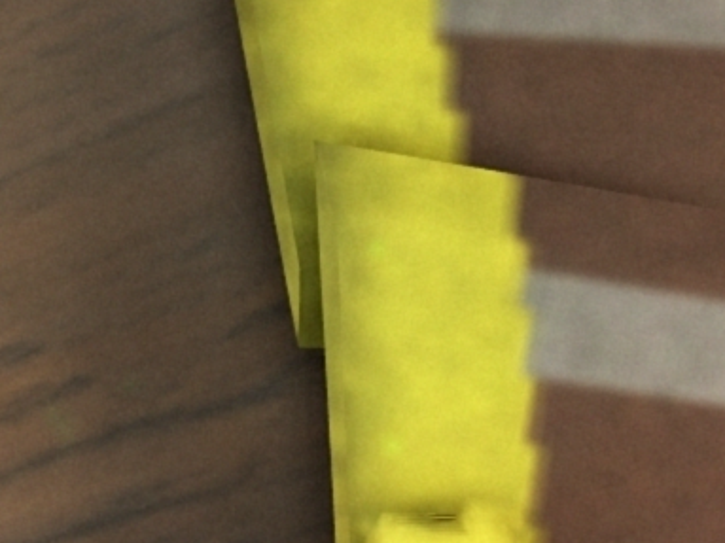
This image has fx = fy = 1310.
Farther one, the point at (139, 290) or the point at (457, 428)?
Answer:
the point at (139, 290)
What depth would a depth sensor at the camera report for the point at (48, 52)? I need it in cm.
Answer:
12.0 cm
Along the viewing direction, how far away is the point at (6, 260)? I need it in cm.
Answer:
12.1 cm
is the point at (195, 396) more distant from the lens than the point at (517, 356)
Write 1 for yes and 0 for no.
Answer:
1
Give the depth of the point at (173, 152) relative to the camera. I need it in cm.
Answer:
11.8 cm
